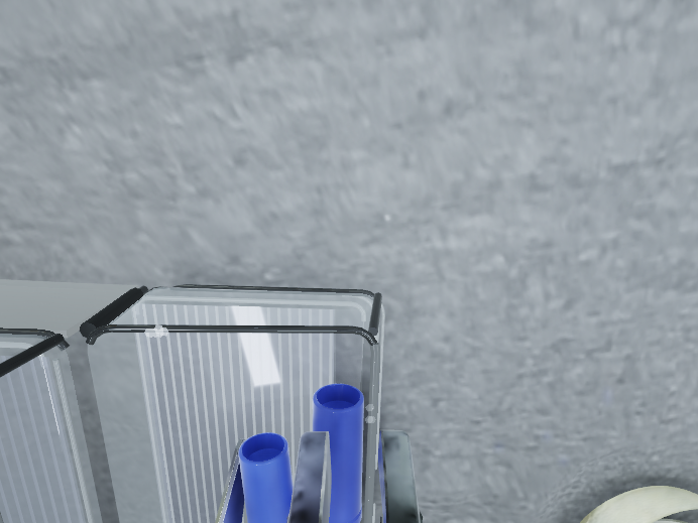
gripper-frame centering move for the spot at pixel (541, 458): Right 2.7 inches; down 1.6 inches
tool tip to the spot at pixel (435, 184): 3.1 inches
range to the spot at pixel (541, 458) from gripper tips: 3.4 inches
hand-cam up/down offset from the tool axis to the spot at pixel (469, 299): Up 0.7 inches
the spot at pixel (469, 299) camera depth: 5.8 inches
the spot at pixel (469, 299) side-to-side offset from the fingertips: Right 1.4 inches
